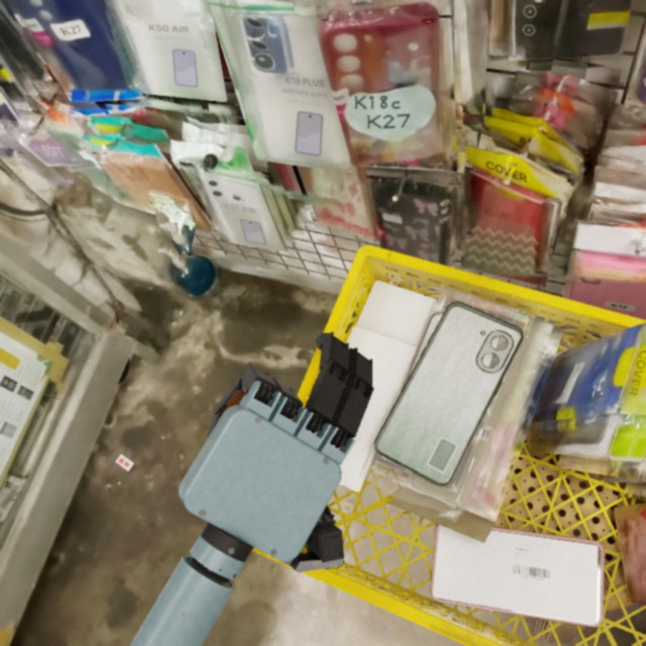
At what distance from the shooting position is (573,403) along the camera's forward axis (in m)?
0.67

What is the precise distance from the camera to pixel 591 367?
2.156 ft

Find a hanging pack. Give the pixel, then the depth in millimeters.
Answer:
[512, 224], 802 millimeters

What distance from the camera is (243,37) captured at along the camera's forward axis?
0.56 m

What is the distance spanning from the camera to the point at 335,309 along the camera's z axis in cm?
75.5

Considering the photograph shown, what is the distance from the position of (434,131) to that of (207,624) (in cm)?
43.2

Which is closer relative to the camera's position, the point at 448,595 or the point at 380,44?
the point at 380,44

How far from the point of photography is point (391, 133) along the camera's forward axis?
1.989 ft

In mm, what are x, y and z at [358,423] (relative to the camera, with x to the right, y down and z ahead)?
(30, 84, 602)

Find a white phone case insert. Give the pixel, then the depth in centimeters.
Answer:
[533,575], 71.9 centimeters

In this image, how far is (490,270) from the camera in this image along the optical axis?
92.6 cm

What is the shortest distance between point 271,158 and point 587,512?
0.49m

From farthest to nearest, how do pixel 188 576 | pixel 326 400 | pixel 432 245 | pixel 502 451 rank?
pixel 432 245 → pixel 502 451 → pixel 326 400 → pixel 188 576

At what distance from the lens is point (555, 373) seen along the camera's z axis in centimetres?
73.7

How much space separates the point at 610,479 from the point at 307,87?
1.597 ft

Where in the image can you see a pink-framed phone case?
[528, 533]

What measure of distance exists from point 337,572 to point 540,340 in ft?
1.02

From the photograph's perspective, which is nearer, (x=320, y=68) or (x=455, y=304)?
(x=320, y=68)

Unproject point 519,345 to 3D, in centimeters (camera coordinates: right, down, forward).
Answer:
(18.9, 2.2, 68.8)

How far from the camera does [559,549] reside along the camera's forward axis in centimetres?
72.3
